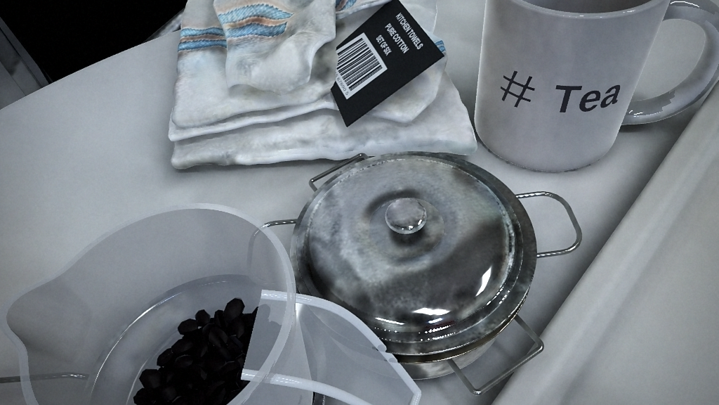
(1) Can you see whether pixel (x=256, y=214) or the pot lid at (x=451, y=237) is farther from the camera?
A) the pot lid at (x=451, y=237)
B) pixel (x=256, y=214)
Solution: B
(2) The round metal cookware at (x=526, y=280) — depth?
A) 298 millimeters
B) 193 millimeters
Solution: B
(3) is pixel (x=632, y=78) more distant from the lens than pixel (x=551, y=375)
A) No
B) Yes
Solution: B
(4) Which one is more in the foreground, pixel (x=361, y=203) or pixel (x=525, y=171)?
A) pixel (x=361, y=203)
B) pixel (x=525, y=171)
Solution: A
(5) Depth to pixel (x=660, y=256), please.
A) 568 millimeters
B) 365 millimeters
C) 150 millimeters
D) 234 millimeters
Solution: D
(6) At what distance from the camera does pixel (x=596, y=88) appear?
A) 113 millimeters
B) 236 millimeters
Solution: B
